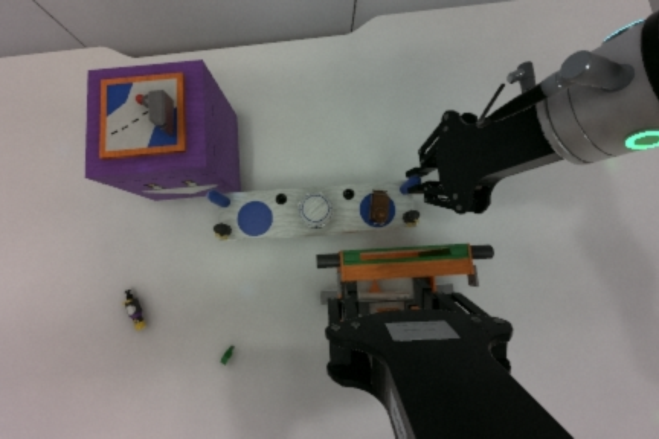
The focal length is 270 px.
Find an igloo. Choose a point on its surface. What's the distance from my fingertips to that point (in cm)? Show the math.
Where the fingertips would meet: at (384, 293), depth: about 20.2 cm
Igloo: at (315, 212), depth: about 28.5 cm
Forward = object depth - fingertip depth = 28.5 - 20.2 = 8.3 cm
Right of the fingertips: about -5.3 cm
Down from the fingertips: about -6.2 cm
Straight-line distance = sqrt(forward^2 + right^2 + down^2) = sqrt(8.3^2 + (-5.3)^2 + (-6.2)^2) = 11.6 cm
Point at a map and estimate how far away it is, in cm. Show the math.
Location: (119, 95)
Edge pixels: (100, 119), (185, 113)
Size in pixels = sqrt((185 - 100)^2 + (119 - 113)^2) = 85 px
Physical size: about 8.1 cm
Distance from the camera = focal length * physical size / size in pixels = 270 * 8.1 / 85 = 25.7 cm
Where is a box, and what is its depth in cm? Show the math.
Location: (215, 156)
Edge pixels: (154, 64), (166, 199)
Size in pixels = sqrt((166 - 154)^2 + (199 - 64)^2) = 136 px
Physical size: about 15.2 cm
Distance from the camera = focal length * physical size / size in pixels = 270 * 15.2 / 136 = 30.2 cm
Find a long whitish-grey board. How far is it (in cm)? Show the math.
Location: (257, 221)
Edge pixels: (218, 216), (413, 202)
Size in pixels = sqrt((413 - 218)^2 + (216 - 202)^2) = 196 px
Physical size: about 23.0 cm
Distance from the camera = focal length * physical size / size in pixels = 270 * 23.0 / 196 = 31.7 cm
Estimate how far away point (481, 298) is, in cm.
34.1
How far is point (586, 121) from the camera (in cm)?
13.0
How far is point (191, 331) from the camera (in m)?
0.342
